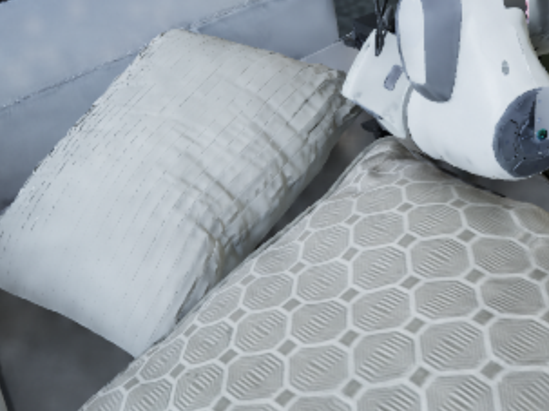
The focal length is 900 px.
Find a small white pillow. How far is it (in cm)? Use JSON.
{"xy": [153, 205], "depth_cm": 84.3}
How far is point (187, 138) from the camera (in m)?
0.877
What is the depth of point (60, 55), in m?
1.118
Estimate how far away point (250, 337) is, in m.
0.692
